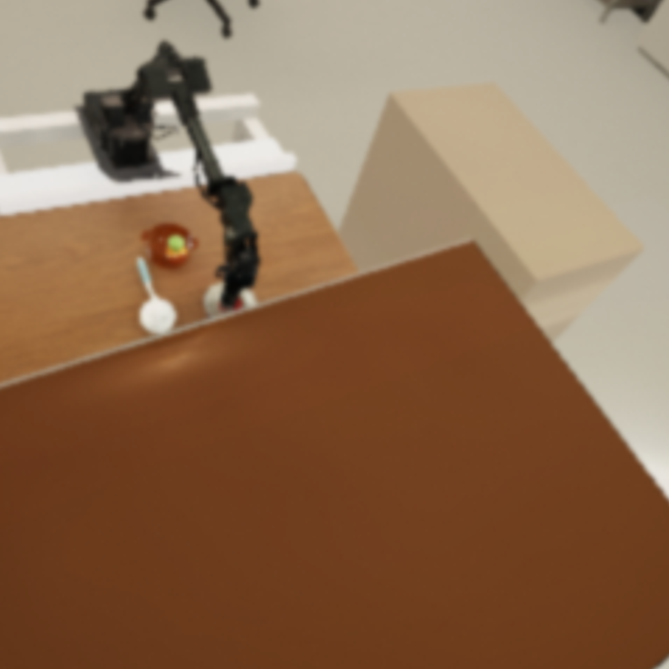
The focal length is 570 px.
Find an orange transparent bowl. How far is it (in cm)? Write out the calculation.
Pixel: (158, 242)
Edge pixels: (145, 246), (198, 246)
Apparent size = 198 - 145 = 53 px
Actual size: about 10.6 cm
Distance from the camera = focal length * actual size / apparent size = 570 * 10.6 / 53 = 114.0 cm
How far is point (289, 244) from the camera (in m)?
1.177
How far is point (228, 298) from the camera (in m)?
0.944
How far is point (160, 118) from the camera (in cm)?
129.3
